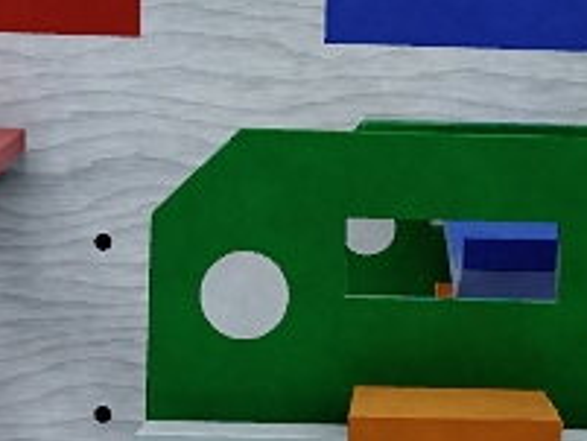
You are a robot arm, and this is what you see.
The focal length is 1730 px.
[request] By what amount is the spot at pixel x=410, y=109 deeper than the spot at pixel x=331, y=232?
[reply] Looks like 162mm.
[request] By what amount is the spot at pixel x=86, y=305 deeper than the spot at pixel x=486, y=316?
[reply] Looks like 176mm.
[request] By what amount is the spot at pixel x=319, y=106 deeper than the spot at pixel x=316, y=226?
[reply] Looks like 163mm.
